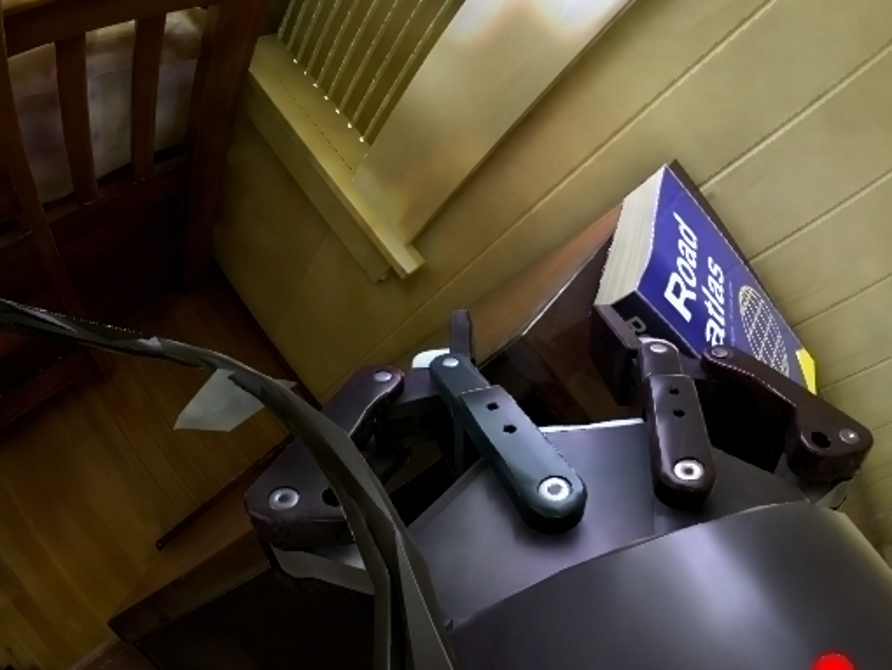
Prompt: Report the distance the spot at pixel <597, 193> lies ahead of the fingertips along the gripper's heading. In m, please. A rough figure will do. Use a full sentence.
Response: The gripper's remaining advance to be level with the spot at pixel <597, 193> is 0.28m.

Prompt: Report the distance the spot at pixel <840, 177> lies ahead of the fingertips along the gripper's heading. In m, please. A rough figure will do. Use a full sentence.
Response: The gripper's remaining advance to be level with the spot at pixel <840, 177> is 0.13m.

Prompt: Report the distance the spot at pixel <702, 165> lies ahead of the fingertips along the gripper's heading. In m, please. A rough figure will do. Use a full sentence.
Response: The gripper's remaining advance to be level with the spot at pixel <702, 165> is 0.21m.

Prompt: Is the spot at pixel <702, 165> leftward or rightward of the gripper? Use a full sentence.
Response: The lateral correction needed for the spot at pixel <702, 165> is to the right.

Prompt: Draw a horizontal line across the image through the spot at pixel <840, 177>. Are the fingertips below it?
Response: Yes.

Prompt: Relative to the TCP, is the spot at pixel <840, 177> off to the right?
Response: Yes.

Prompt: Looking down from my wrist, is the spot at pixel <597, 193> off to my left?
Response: No.

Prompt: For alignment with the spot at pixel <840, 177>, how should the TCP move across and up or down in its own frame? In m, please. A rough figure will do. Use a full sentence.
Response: The alignment correction needed for the spot at pixel <840, 177> in the gripper's own frame is 0.29m to the right and 0.06m up.

